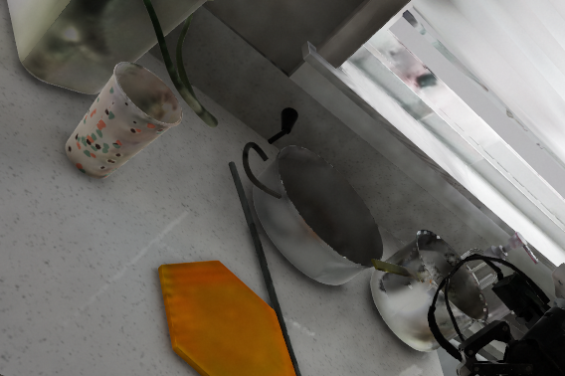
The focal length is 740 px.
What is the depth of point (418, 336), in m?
1.103
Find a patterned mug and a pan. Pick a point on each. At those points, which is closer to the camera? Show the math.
Patterned mug: at (91, 149), depth ≈ 78.8 cm
Pan: at (337, 222), depth ≈ 119.1 cm
Comparison: 78.8 < 119.1
Answer: patterned mug
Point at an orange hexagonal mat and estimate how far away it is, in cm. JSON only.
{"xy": [239, 364], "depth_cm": 79.0}
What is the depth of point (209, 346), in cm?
77.2
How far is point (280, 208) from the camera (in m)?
1.005
